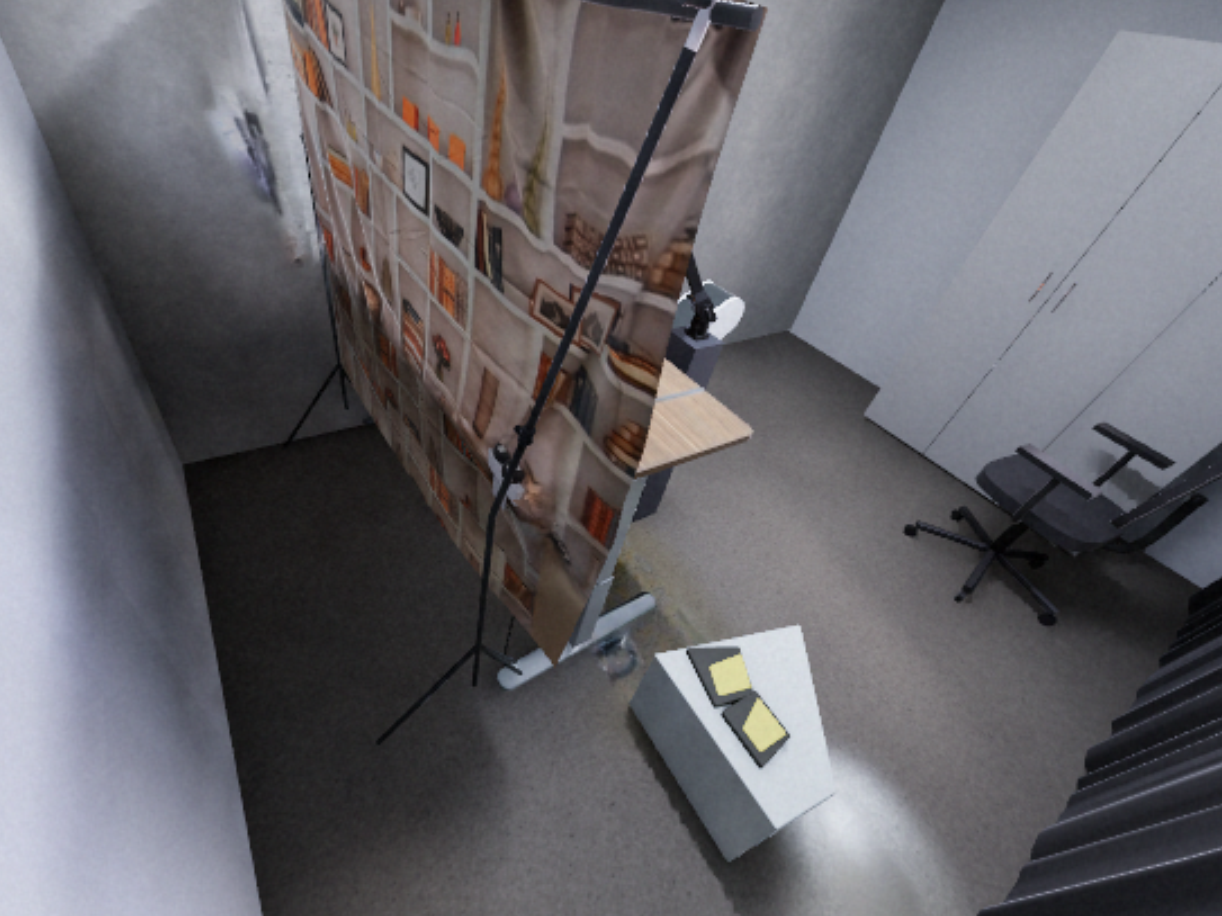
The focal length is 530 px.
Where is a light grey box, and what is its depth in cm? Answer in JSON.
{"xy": [732, 768], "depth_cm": 131.4}
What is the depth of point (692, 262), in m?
1.61
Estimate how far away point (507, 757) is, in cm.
154.0
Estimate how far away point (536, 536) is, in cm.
113.6
